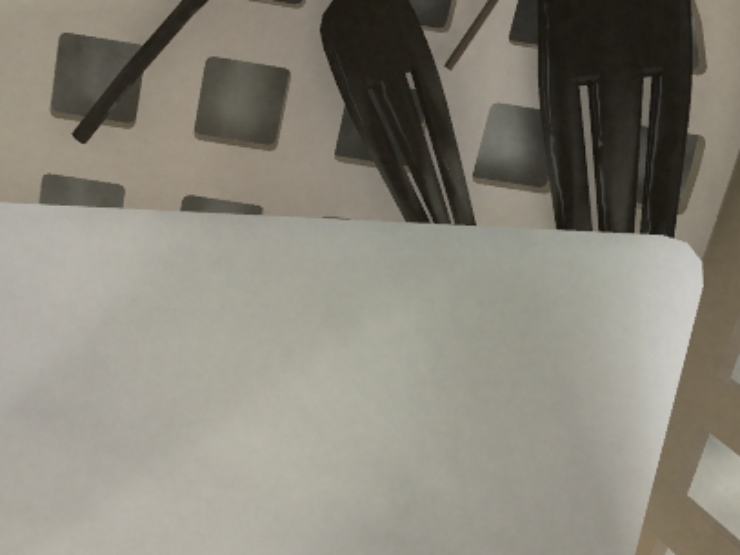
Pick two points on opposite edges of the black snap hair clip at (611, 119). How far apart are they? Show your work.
Real size ≈ 1.4 cm
Opposite edges: (541, 119), (689, 119)
Size in pixels = 689 - 541 = 148 px
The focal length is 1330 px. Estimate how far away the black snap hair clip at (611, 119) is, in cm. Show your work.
Distance = focal length · real size / size in pixels = 1330 · 1.4 / 148 = 12.6 cm
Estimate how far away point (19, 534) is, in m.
0.112
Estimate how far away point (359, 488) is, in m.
0.110
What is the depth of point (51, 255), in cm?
10.1
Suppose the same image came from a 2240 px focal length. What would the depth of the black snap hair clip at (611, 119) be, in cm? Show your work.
Distance = focal length · real size / size in pixels = 2240 · 1.4 / 148 = 21.2 cm
